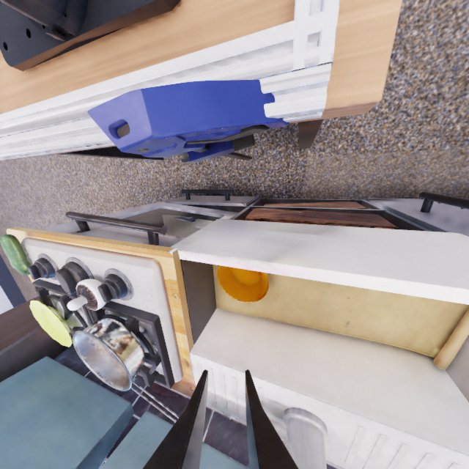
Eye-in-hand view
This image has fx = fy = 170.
Input: Distance between end-effector fingertips and the yellow green plate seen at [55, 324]? [millimeters] Number only.
Output: 355
Input: What's the planar correction from the current tool axis to the stove knob seen at [72, 270]? [millimeters]
Output: left by 216 / up by 57
Input: Can you tell me the distance from the gripper's fingers to the green vegetable? [millimeters] Number only.
Output: 389
Input: I need to know which of the spot at pixel [120, 459] and the spot at pixel [262, 294] is closer to the gripper fingertips.
Output: spot at pixel [262, 294]
Input: does the gripper need to shift right to line up with the spot at pixel [166, 369]
Output: No.
Input: Along the line the hand is pointing, how far ahead of the fingertips does the stove knob seen at [72, 270] lie? [millimeters] Number only.
Output: 111
